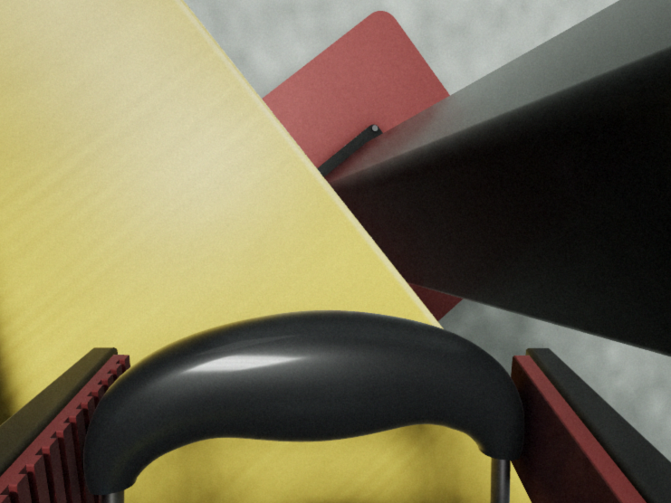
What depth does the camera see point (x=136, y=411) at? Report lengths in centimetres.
around 8.4 cm

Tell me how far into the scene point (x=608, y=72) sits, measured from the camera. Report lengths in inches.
around 8.1 in

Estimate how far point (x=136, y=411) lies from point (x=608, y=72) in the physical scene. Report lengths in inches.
around 7.9 in

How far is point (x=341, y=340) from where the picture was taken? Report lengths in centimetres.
around 9.0 cm

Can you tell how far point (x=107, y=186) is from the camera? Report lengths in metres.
around 0.168 m

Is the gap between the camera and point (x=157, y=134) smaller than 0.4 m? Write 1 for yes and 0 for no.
1

